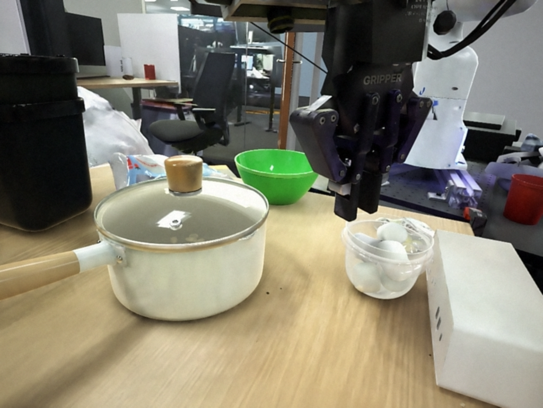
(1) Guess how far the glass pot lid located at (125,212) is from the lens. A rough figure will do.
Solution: Around 11 inches
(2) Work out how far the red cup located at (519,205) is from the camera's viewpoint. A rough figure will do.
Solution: Around 23 inches
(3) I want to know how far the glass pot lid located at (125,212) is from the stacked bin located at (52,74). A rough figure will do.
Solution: Around 9 inches
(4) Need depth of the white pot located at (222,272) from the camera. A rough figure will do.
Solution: Around 11 inches
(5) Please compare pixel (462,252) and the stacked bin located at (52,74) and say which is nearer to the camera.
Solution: Pixel (462,252)
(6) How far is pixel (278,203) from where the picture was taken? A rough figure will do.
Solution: Around 21 inches
